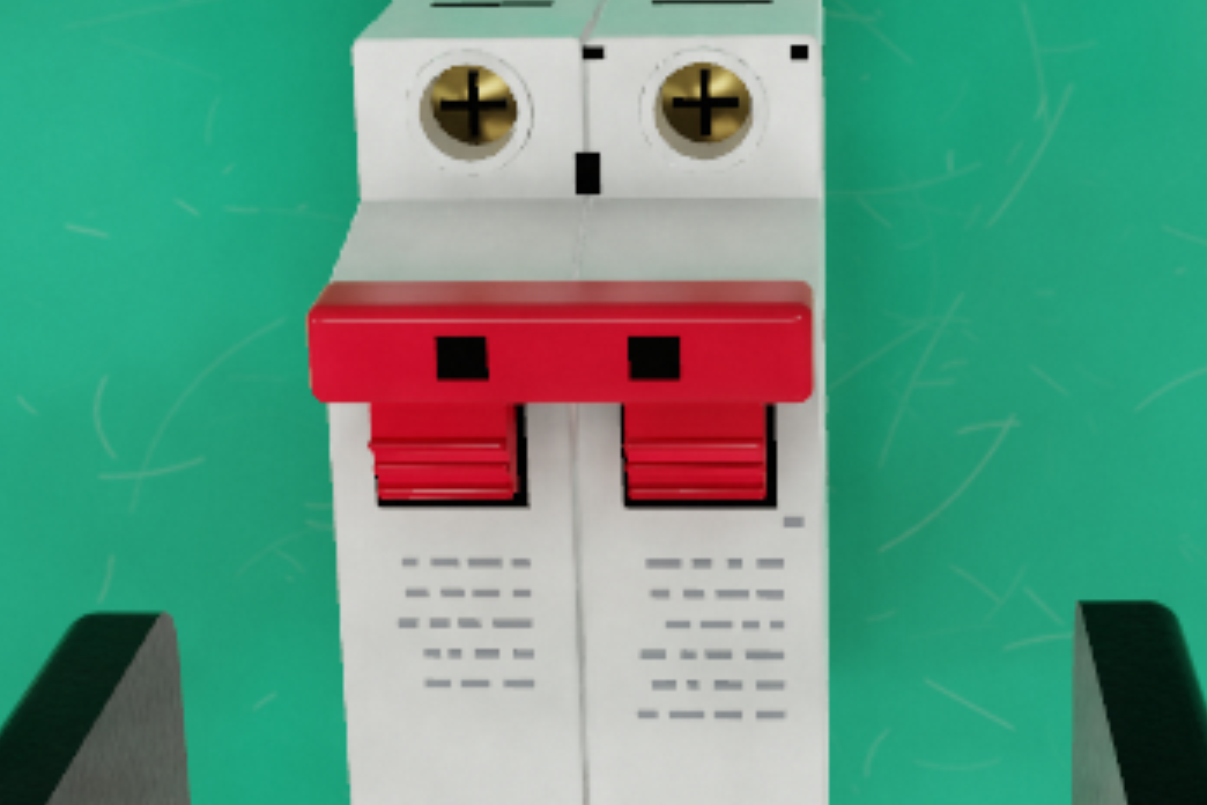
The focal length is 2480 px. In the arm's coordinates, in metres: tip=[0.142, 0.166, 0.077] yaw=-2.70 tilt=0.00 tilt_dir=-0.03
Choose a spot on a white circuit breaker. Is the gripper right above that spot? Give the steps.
White circuit breaker: at (521, 473)
Going straight down, the gripper lands at: (645, 613)
Offset right in the image ≈ -0.009 m
Offset up in the image ≈ 0.011 m
Image right, in the arm's axes = (cos(yaw), sin(yaw)) = (cos(-2.70), sin(-2.70)) = (-0.904, -0.427)
Image up, in the arm's axes = (-sin(yaw), cos(yaw)) = (0.427, -0.904)
Move = offset right · image right + offset up · image up = -0.009 · (-0.904, -0.427) + 0.011 · (0.427, -0.904) = (0.013, -0.006) m
Target = tip + move = (0.142, 0.166) + (0.013, -0.006) = (0.155, 0.160) m
Distance to move = √(0.013² + (-0.006)²) = 0.014 m
Lined up (within 0.02 m)? 0.014 < 0.02, so yes
